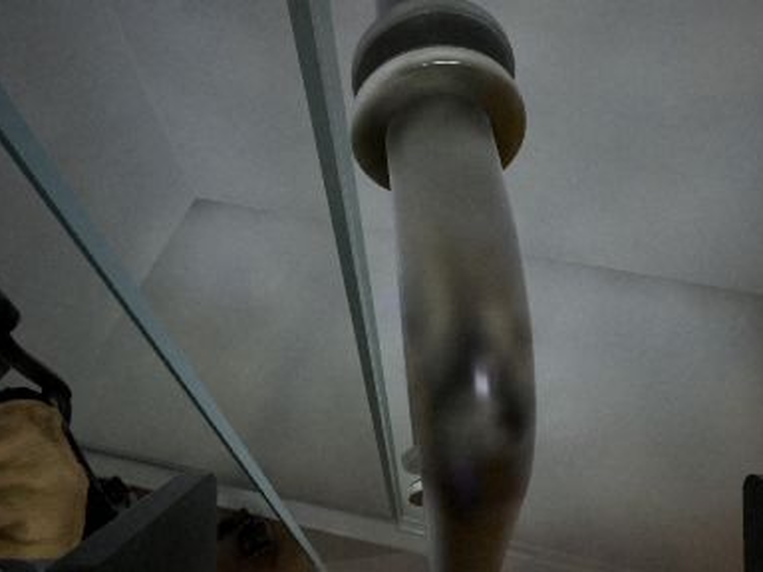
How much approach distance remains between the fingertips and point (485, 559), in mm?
Something like 8 mm.

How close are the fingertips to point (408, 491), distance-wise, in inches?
Roughly 6.5 in.

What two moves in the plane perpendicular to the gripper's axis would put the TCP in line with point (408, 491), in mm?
It's 21 mm to the left and 47 mm down in the gripper's frame.

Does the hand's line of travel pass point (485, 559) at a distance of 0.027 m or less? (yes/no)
Yes

